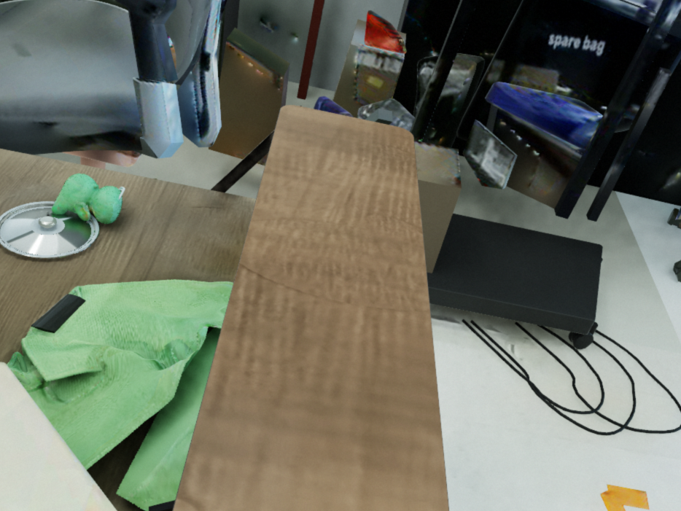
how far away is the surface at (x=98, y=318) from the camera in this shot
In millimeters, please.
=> 634 mm
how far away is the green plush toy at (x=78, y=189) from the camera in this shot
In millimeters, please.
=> 743 mm
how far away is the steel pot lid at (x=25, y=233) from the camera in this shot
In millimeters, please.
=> 710 mm
